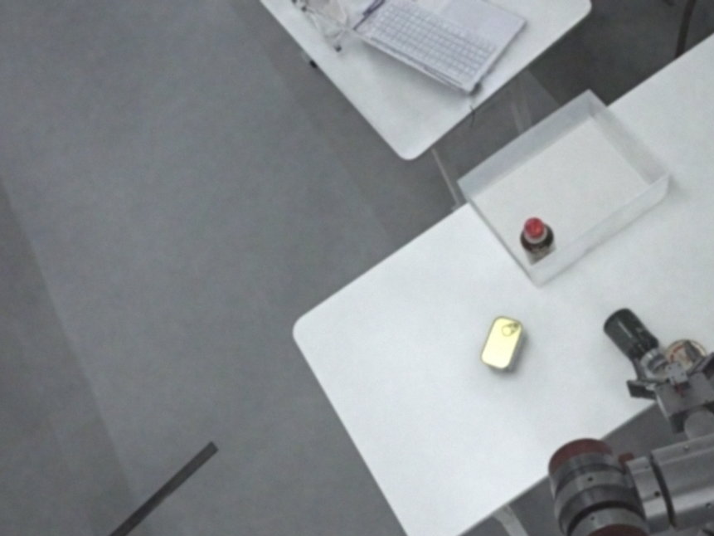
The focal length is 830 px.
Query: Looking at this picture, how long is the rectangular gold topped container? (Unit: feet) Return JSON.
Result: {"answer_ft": 0.3}
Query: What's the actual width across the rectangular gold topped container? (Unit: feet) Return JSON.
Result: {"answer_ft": 0.2}
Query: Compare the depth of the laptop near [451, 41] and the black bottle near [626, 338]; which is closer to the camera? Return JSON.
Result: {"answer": "black bottle"}
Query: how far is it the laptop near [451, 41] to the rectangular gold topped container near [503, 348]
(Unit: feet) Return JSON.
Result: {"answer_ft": 2.9}
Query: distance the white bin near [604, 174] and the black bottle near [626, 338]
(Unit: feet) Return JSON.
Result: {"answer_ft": 1.3}
